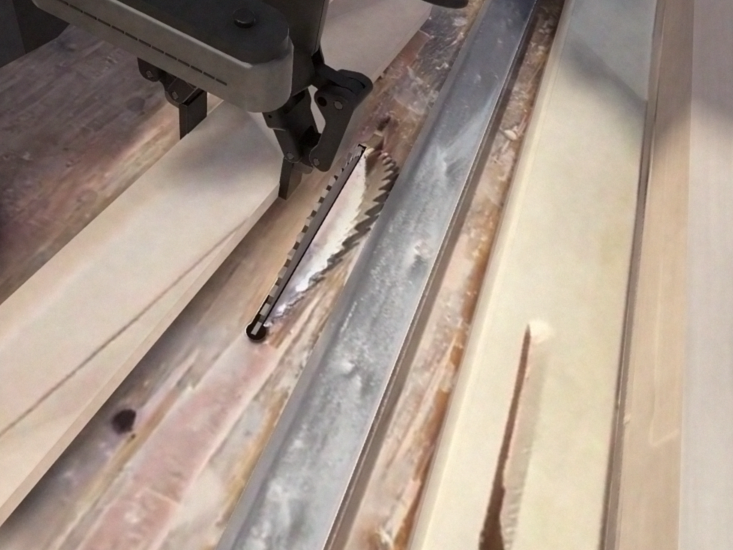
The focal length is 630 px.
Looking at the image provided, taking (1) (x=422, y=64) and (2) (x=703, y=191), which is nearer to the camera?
(2) (x=703, y=191)

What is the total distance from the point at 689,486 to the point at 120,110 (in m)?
0.422

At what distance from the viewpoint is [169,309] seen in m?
0.342

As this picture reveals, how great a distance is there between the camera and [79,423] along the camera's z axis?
0.304 m

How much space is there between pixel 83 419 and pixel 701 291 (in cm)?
34.2

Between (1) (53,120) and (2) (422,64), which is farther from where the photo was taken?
(2) (422,64)

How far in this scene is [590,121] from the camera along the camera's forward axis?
497 millimetres

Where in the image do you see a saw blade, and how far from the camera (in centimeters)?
(315,220), 40.7 centimeters

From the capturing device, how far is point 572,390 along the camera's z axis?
350 millimetres

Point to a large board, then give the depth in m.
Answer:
(541, 326), 0.371 m

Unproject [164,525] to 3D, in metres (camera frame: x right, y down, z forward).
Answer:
(-0.098, 0.122, 0.309)

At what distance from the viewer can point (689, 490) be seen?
29.0cm

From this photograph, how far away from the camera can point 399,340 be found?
0.393 m

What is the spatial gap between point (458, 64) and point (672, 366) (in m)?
0.342

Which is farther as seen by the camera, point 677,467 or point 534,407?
point 534,407

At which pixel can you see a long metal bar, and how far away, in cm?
[352, 368], 37.5 cm

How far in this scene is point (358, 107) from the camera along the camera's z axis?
0.348 m

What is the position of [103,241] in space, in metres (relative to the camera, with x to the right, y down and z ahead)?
(-0.147, -0.019, 0.356)

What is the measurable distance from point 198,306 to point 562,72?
1.168 ft

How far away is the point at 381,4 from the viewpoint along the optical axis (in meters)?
0.555
